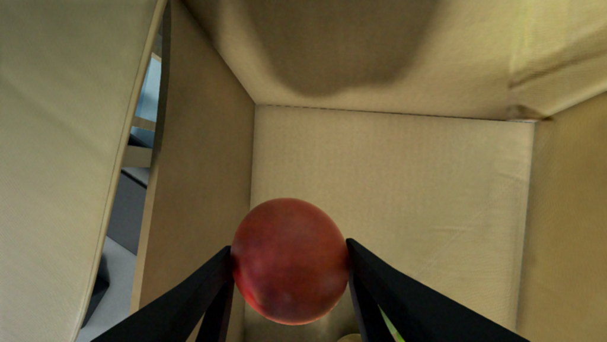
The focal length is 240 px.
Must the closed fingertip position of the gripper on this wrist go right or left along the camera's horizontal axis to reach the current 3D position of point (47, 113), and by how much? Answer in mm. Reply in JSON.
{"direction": "left", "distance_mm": 75}

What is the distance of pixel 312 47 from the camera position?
6.19 inches

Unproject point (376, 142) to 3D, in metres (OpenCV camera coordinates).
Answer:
(0.074, -0.029, 0.243)

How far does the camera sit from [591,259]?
171mm

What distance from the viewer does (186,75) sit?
138mm

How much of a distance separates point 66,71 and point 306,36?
11.8cm

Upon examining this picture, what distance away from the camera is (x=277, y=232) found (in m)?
0.088

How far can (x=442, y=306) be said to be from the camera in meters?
0.056

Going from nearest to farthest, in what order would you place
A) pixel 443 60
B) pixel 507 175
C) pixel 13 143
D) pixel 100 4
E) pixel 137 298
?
pixel 100 4, pixel 13 143, pixel 137 298, pixel 443 60, pixel 507 175

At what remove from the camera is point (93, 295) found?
0.525 meters

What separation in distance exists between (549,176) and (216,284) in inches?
11.08

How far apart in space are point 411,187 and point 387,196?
0.025 metres

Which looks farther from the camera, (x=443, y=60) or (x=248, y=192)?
(x=248, y=192)

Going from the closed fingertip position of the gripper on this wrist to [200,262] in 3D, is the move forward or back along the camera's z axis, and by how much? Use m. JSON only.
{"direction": "forward", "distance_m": 0.061}

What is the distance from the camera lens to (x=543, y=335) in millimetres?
208

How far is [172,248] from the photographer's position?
141mm

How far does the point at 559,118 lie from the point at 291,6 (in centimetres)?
24.6

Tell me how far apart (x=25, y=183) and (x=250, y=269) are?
90 mm

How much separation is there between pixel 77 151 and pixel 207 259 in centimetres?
12.4

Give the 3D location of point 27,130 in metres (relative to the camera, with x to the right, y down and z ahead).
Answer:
(-0.093, -0.014, 0.081)

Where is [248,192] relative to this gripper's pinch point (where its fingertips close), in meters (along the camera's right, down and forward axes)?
(-0.050, -0.016, 0.135)

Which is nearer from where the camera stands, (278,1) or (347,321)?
(278,1)

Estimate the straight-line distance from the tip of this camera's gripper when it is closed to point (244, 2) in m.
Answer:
0.128

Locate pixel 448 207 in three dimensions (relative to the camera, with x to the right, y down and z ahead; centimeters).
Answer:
(14.5, 3.6, 23.9)

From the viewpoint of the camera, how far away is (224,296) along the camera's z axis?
0.093 meters

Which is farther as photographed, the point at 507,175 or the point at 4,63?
the point at 507,175

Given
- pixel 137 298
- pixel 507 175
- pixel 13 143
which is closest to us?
pixel 13 143
